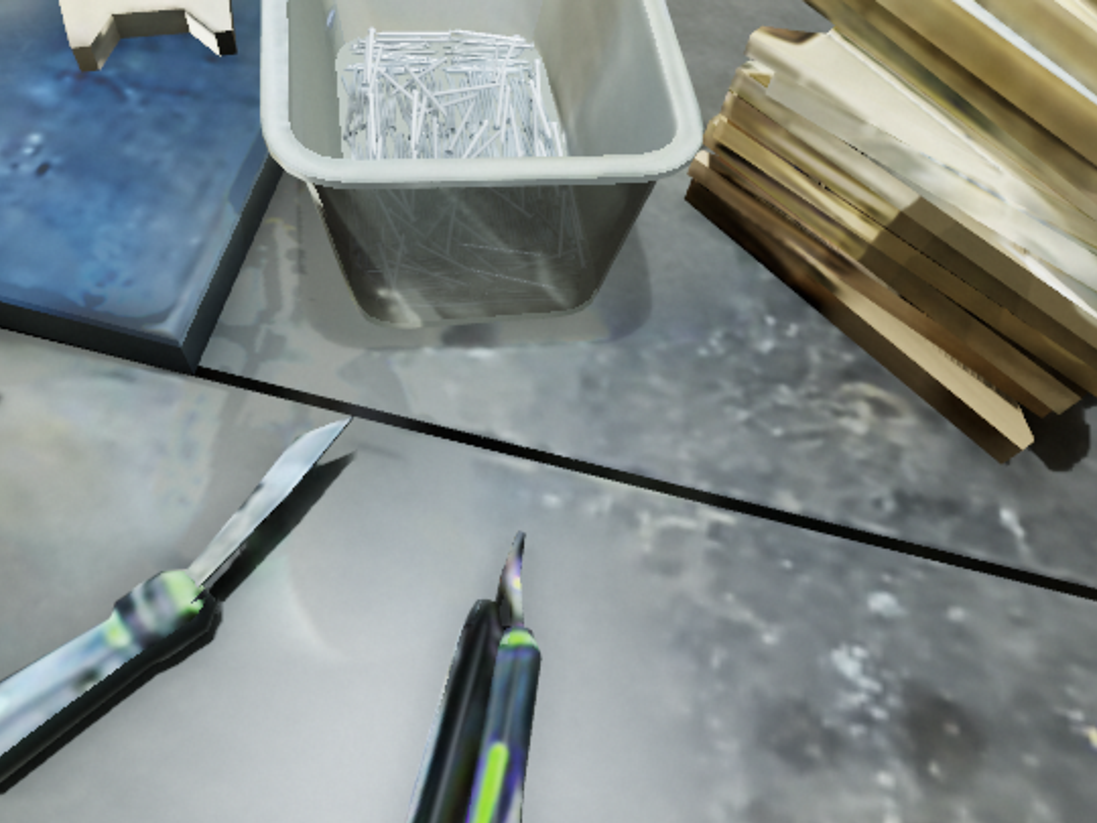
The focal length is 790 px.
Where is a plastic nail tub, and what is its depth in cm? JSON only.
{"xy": [458, 218], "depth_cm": 23.2}
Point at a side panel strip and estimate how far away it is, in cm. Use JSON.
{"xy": [955, 25], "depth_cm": 22.0}
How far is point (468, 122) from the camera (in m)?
0.32
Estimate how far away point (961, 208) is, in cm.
24.5
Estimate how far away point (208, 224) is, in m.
0.27
